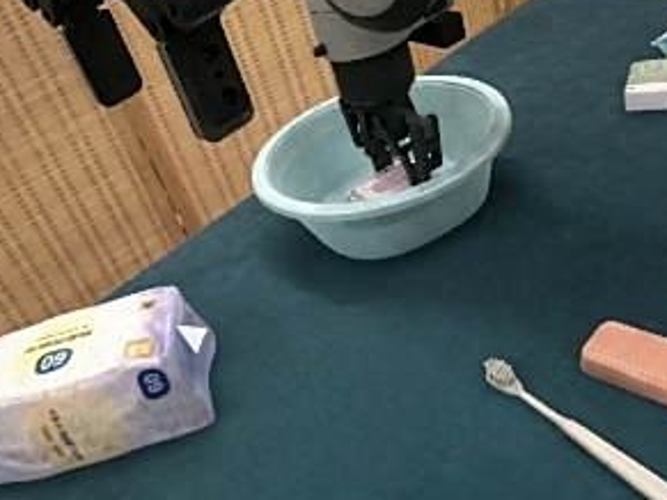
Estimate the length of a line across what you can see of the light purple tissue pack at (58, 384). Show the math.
True size ~ 13.0 cm
Endpoints: (39, 323), (85, 465)
Size in the image = sqrt((85 - 39)**2 + (465 - 323)**2) = 149 px
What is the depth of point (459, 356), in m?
0.560
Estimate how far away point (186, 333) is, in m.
0.596
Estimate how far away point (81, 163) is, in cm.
133.9
